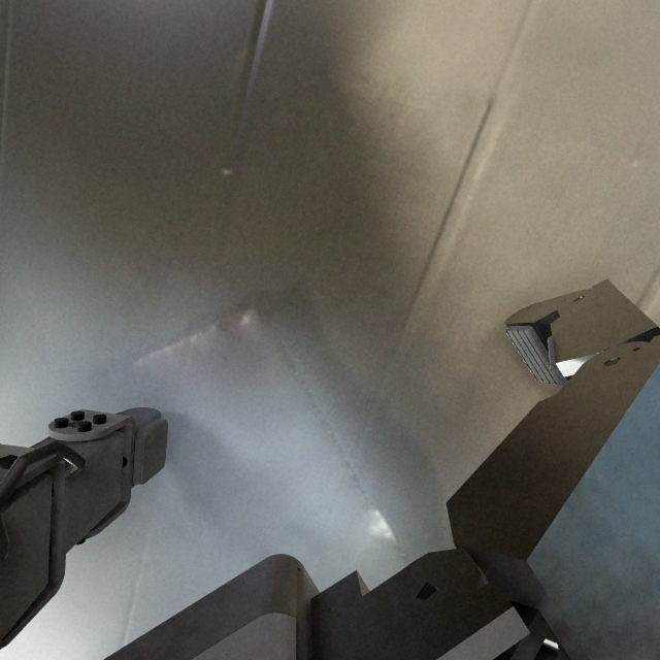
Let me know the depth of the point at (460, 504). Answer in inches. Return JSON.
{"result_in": 2.9}

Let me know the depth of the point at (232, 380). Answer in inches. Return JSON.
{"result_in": 7.3}

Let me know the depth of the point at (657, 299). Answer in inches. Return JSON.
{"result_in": 6.6}

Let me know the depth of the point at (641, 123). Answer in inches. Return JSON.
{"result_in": 5.8}

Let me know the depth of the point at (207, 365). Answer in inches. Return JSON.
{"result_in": 7.2}

